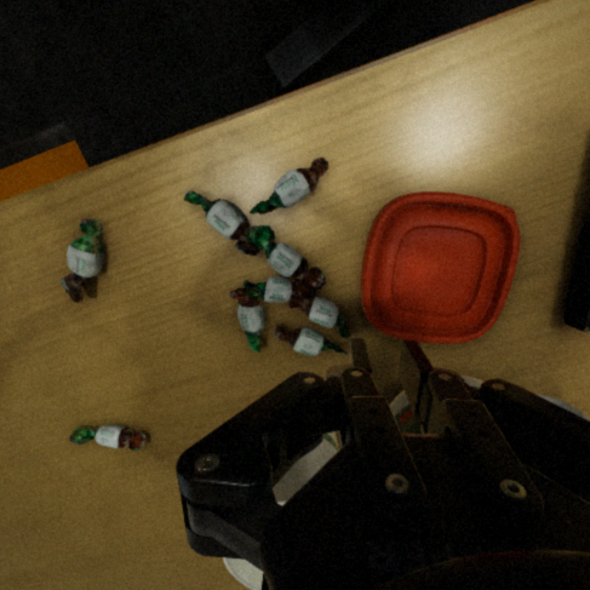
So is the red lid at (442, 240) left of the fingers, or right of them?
Right.
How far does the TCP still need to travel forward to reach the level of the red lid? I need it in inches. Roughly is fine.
3 in.
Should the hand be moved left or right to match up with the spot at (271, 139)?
Left.
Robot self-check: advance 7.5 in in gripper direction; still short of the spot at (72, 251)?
Nope.
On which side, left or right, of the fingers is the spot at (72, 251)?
Left.
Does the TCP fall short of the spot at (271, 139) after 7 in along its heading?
Nope.
